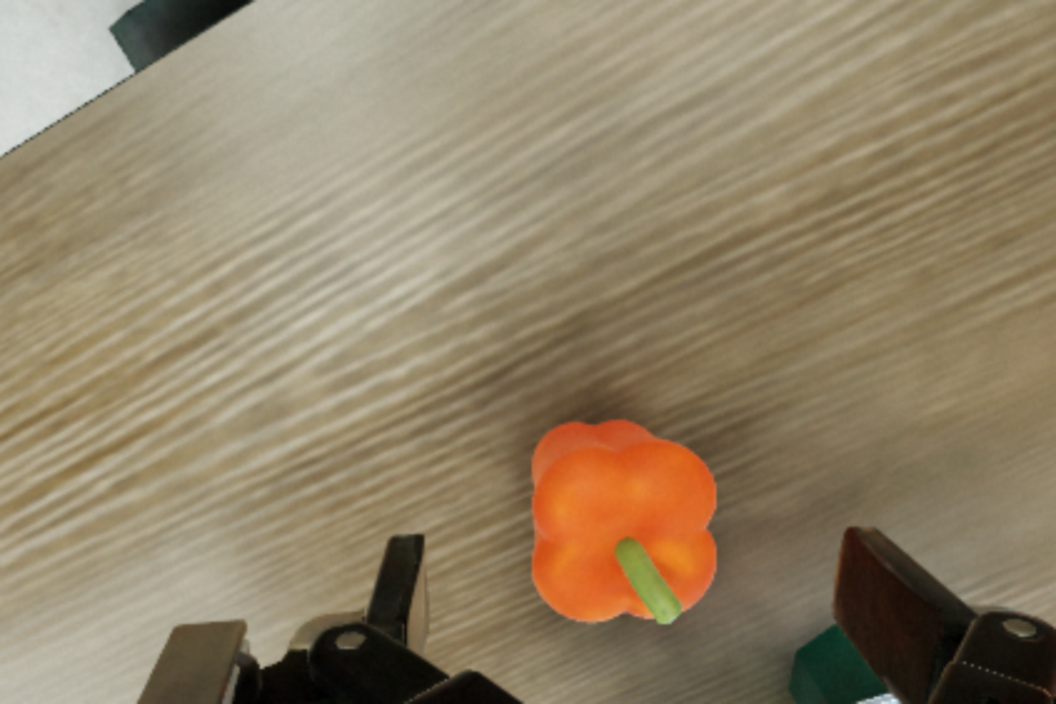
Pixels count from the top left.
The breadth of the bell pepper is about 4.1 cm.
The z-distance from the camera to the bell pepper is 17.3 cm.
